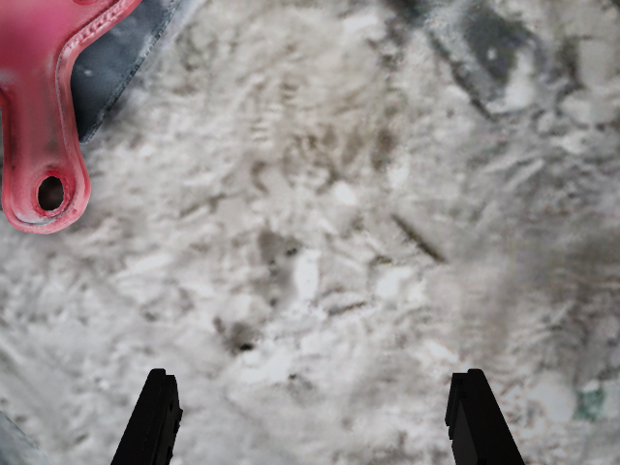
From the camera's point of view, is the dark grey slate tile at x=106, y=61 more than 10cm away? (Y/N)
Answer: Y.
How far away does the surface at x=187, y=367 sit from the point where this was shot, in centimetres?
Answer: 24.8
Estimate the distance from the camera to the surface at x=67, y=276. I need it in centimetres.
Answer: 24.7
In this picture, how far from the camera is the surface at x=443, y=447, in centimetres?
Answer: 25.1
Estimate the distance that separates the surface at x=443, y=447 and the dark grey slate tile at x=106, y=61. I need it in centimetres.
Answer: 22.0
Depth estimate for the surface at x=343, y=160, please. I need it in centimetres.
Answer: 26.0
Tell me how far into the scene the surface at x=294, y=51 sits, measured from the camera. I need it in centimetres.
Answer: 26.4
